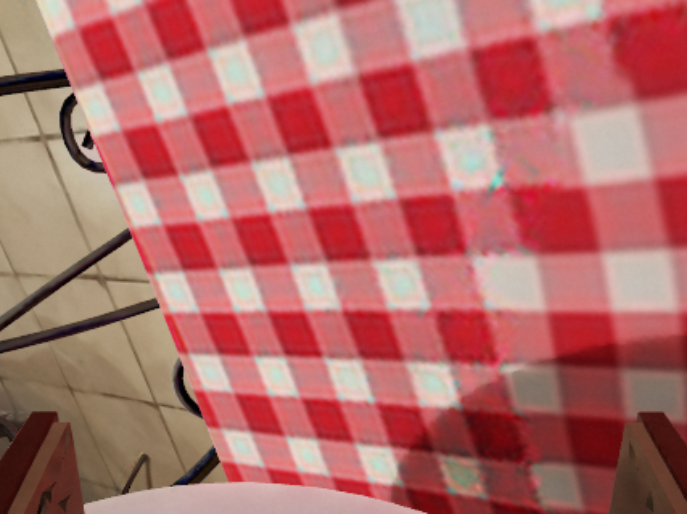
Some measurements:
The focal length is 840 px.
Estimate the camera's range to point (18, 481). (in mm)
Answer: Roughly 101 mm
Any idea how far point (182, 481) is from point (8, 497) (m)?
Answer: Roughly 0.485 m
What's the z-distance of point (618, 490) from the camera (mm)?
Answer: Roughly 116 mm
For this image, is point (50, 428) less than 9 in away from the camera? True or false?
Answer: True
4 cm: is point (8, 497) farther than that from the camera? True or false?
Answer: True
